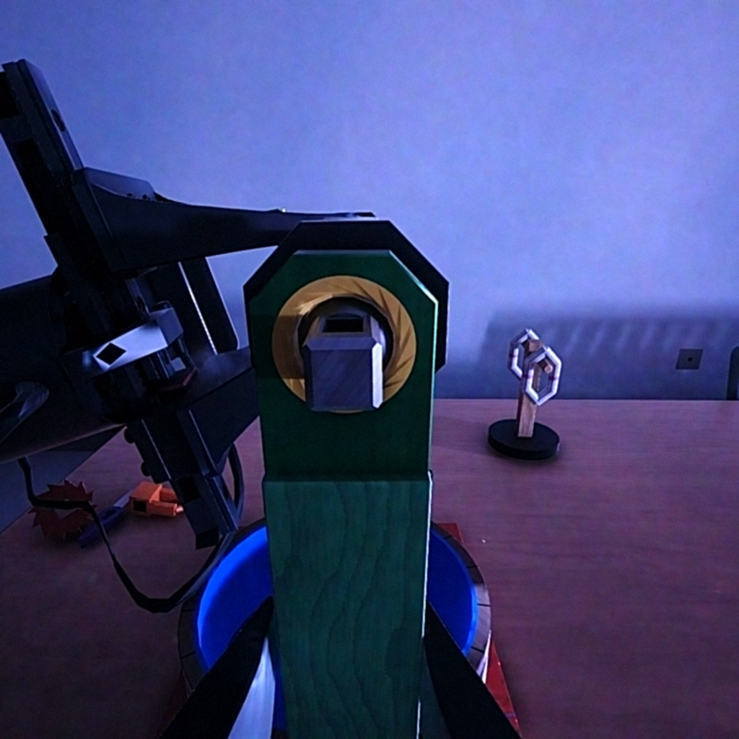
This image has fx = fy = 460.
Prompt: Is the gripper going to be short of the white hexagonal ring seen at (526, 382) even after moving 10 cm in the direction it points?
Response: yes

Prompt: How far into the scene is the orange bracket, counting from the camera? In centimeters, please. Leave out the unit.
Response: 31.7

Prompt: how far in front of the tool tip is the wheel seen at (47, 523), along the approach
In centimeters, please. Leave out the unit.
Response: 16.9

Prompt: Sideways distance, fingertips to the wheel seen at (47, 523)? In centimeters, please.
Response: left: 19.6

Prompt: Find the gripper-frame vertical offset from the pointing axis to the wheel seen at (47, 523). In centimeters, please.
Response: down: 9.9

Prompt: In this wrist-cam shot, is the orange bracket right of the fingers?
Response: no

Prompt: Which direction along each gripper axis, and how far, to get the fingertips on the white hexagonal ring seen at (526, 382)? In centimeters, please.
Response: right: 12.9; down: 3.9; forward: 25.9

